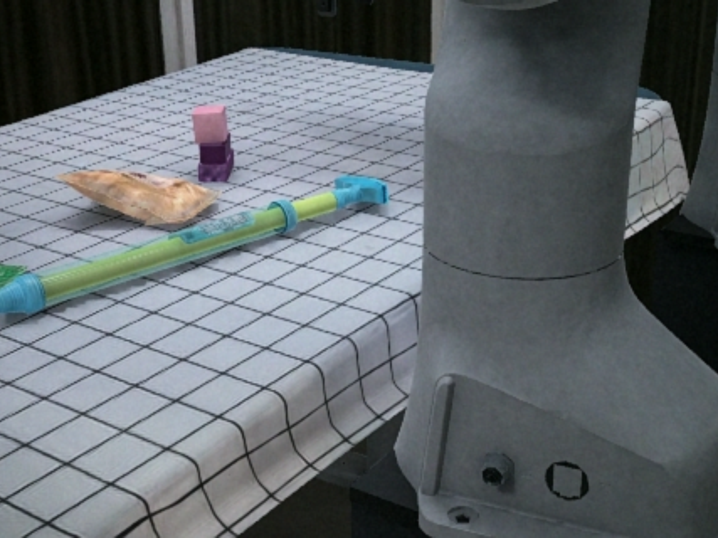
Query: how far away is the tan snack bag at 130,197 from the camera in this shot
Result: 1073 millimetres.
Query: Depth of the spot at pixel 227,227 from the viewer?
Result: 1000 millimetres.
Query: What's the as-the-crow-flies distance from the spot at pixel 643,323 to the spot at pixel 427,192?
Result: 137 millimetres.
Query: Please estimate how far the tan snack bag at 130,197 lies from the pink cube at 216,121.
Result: 164 millimetres.
